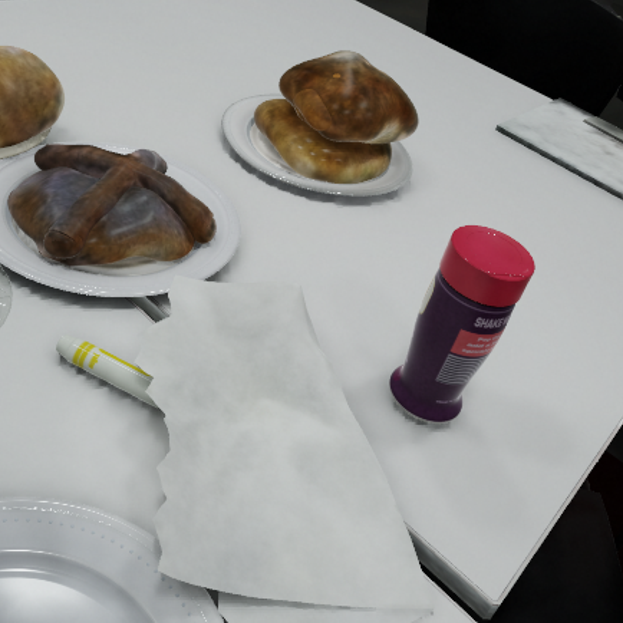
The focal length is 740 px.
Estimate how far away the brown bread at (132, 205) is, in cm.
50.0
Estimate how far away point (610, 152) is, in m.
0.919
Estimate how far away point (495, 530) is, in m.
0.406
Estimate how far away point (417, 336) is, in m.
0.441
